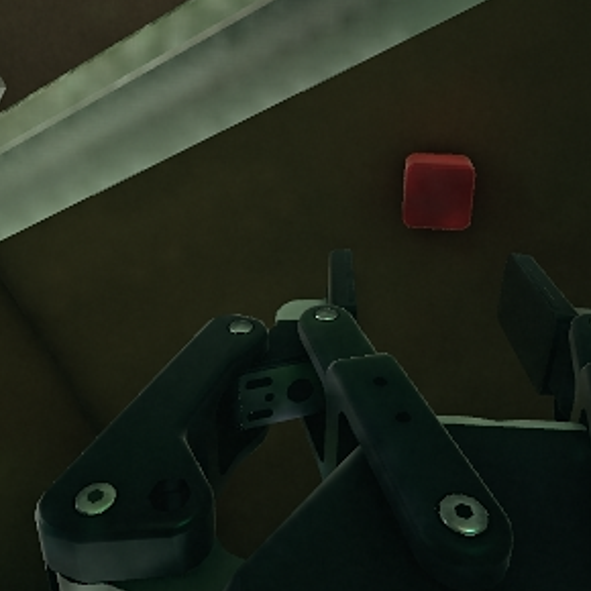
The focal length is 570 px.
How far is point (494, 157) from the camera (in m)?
0.234
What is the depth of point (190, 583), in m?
0.075
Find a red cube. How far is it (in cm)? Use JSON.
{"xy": [426, 190], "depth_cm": 21.7}
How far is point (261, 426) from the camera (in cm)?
12.3
